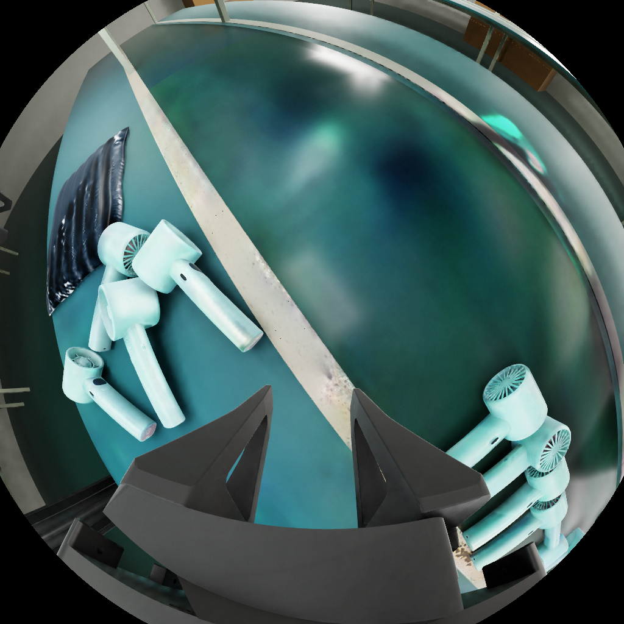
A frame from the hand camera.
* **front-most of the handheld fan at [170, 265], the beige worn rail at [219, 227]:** The handheld fan
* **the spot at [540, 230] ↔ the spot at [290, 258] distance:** 0.322 metres
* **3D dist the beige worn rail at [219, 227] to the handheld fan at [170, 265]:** 0.070 metres
